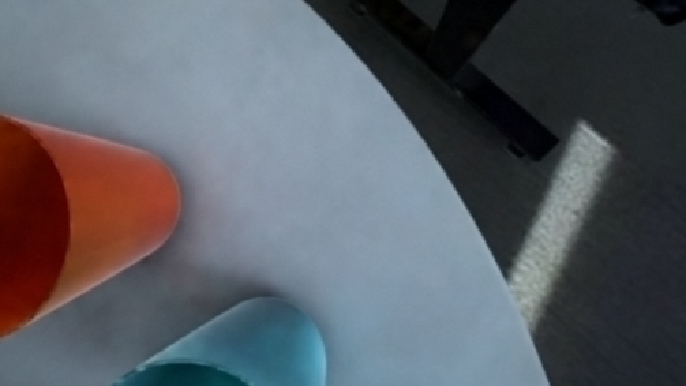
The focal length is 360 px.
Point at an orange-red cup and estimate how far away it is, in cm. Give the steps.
Location: (87, 210)
Edges: (36, 123), (36, 319)
Size in pixels = 319 - 123 = 196 px
Real size ≈ 6.4 cm
Distance from the camera = focal length · real size / size in pixels = 360 · 6.4 / 196 = 11.8 cm
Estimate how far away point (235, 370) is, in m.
0.106
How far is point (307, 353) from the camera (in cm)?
14.6
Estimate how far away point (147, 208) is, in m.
0.160
